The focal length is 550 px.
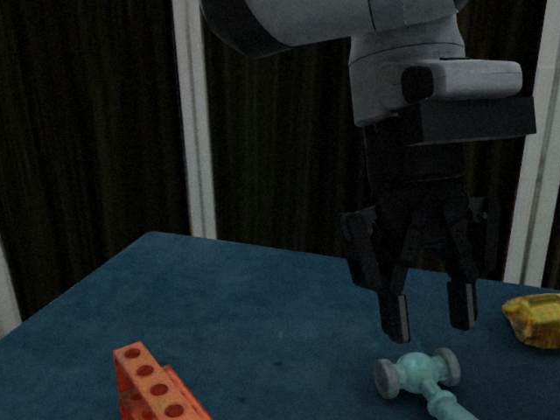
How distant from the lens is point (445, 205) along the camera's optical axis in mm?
419

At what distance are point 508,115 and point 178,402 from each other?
0.30 meters

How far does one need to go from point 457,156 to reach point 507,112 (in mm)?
49

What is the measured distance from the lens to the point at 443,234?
42.8 cm

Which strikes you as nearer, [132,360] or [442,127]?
[442,127]

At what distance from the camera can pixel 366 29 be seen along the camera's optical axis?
1.153 ft

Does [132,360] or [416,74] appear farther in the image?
[132,360]

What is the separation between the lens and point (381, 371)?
49.4cm

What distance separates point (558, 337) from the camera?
55.8 cm

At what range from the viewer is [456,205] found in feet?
1.42

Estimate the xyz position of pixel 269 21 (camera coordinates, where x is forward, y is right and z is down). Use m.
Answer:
(0.340, -0.006, -0.117)

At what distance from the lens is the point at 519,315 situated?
0.59m

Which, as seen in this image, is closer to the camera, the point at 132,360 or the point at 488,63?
the point at 488,63

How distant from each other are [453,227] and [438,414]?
0.524 feet

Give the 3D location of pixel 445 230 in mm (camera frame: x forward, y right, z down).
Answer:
(427, 128, 16)

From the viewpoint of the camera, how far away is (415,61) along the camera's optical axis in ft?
1.22
